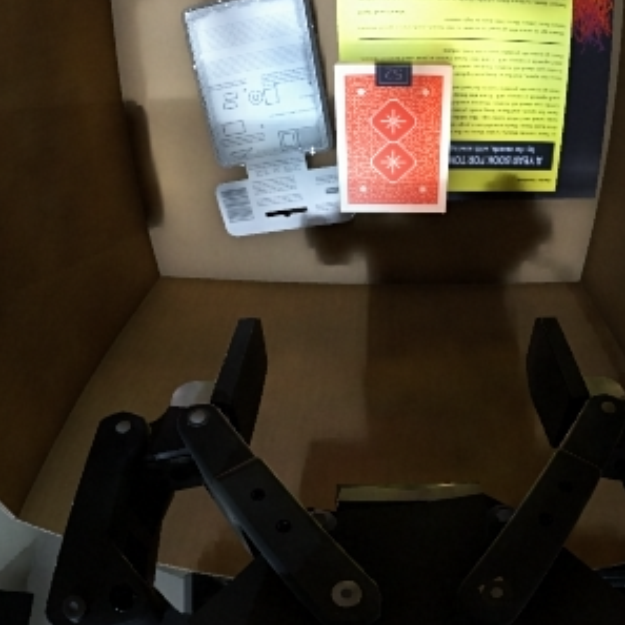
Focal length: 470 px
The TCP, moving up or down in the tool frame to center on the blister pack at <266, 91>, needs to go 4 cm up.
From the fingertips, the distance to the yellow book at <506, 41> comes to 19 cm.
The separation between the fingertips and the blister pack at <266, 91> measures 20 cm.
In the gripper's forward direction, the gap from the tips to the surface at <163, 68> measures 21 cm.
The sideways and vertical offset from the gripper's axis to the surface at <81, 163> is 21 cm left and 1 cm up.
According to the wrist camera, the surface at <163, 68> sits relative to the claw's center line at 6 cm up.
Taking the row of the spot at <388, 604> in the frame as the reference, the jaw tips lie above it.
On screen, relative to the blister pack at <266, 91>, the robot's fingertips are lower.
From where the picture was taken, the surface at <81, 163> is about 28 cm away.
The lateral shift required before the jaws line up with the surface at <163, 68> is 16 cm left.
